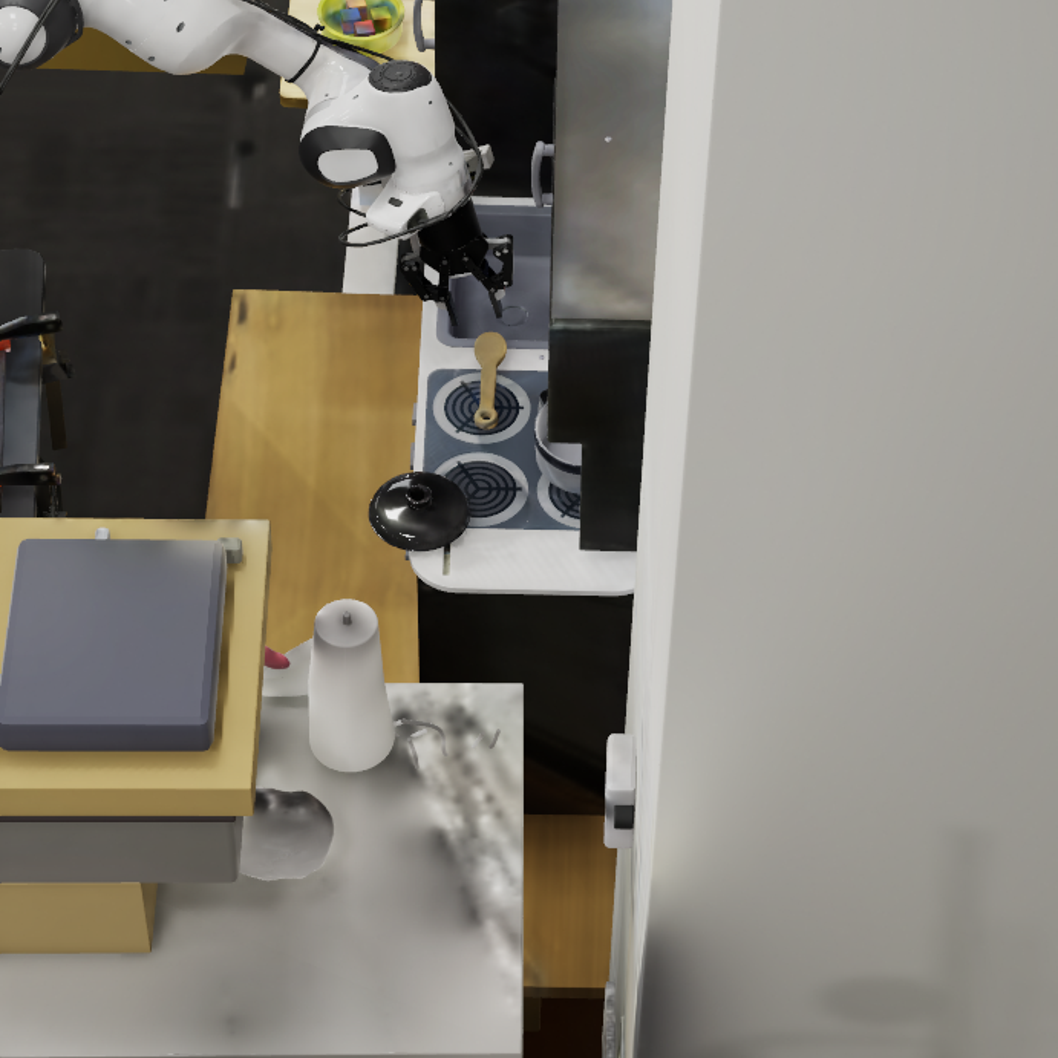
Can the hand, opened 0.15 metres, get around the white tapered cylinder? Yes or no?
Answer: yes
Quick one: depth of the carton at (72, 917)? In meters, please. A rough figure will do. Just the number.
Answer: 3.3
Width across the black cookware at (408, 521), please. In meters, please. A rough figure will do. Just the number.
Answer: 0.1
